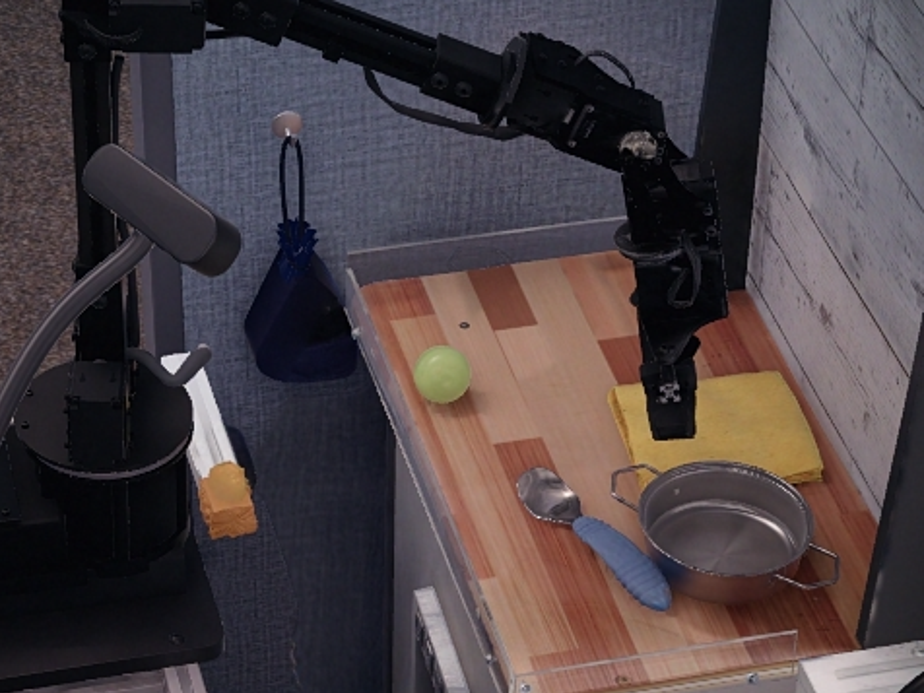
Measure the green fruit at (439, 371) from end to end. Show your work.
Physical size ≈ 3.4 cm
Endpoints: (421, 353), (461, 393)
Size in pixels = sqrt((461 - 421)^2 + (393 - 353)^2) = 57 px
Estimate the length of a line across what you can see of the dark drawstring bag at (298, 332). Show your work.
Physical size ≈ 8.4 cm
Endpoints: (274, 258), (315, 381)
Size in pixels = sqrt((315 - 274)^2 + (381 - 258)^2) = 130 px
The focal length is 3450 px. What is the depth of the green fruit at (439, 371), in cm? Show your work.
Distance = focal length * physical size / size in pixels = 3450 * 3.4 / 57 = 205.8 cm
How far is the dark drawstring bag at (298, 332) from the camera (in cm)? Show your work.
Distance = focal length * physical size / size in pixels = 3450 * 8.4 / 130 = 222.9 cm
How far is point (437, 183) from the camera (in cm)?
219.6
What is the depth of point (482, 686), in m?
1.999
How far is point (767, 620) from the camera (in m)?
1.936
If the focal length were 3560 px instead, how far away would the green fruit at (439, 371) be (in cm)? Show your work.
Distance = focal length * physical size / size in pixels = 3560 * 3.4 / 57 = 212.4 cm
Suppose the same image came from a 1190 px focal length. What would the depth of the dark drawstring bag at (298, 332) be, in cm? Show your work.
Distance = focal length * physical size / size in pixels = 1190 * 8.4 / 130 = 76.9 cm
